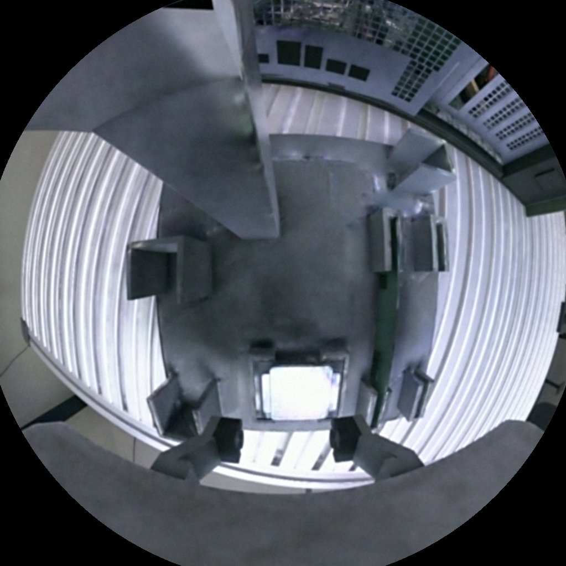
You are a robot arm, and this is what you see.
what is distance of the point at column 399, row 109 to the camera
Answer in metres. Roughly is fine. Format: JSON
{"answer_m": 0.11}

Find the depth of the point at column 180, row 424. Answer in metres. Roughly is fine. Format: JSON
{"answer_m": 0.11}

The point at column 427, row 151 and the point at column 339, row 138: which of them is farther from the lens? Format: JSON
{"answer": "point at column 339, row 138"}

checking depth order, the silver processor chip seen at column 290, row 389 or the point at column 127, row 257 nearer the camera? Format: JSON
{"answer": "point at column 127, row 257"}

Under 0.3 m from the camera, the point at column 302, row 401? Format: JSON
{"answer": true}

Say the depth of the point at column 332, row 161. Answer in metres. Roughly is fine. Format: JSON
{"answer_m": 0.12}

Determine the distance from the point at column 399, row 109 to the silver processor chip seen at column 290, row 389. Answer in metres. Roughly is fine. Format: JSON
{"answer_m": 0.24}

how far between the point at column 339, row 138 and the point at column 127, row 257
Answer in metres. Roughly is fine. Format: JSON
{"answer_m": 0.16}

